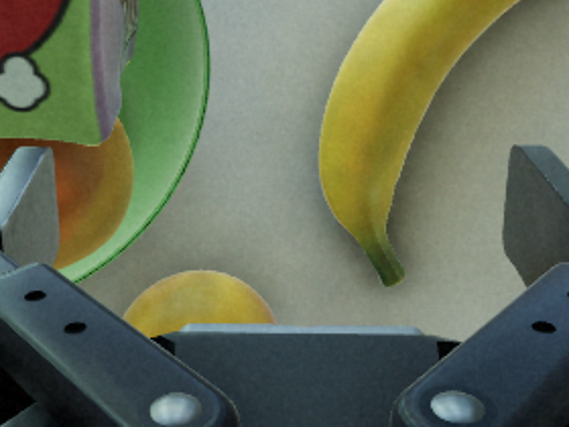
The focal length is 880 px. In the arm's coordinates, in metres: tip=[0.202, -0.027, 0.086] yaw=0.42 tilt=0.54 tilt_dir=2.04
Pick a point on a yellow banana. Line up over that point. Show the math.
Yellow banana: at (374, 157)
Going straight down, the gripper lands at: (277, 234)
Error right in the image ≈ 0.036 m
Error up in the image ≈ 0.024 m
Image right, in the arm's axes = (cos(yaw), sin(yaw)) = (cos(0.42), sin(0.42)) = (0.913, 0.408)
Image up, in the arm's axes = (-sin(yaw), cos(yaw)) = (-0.408, 0.913)
Move = error right × image right + error up × image up = 0.036 × (0.913, 0.408) + 0.024 × (-0.408, 0.913) = (0.023, 0.037) m
Goal = tip + move = (0.202, -0.027) + (0.023, 0.037) = (0.225, 0.010) m
Distance to move = √(0.023² + 0.037²) = 0.044 m
Lined up already (within 0.02 m)? 0.044 ≥ 0.02, so no
